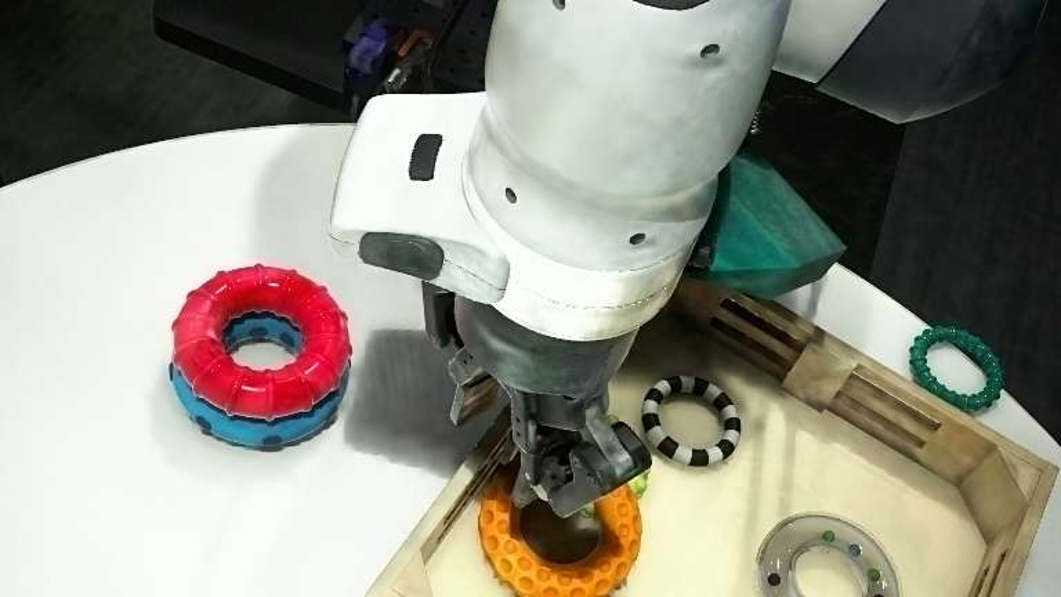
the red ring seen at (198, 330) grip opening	9.1 cm.
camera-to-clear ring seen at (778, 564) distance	75.0 cm.
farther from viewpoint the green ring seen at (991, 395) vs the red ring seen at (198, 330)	The green ring.
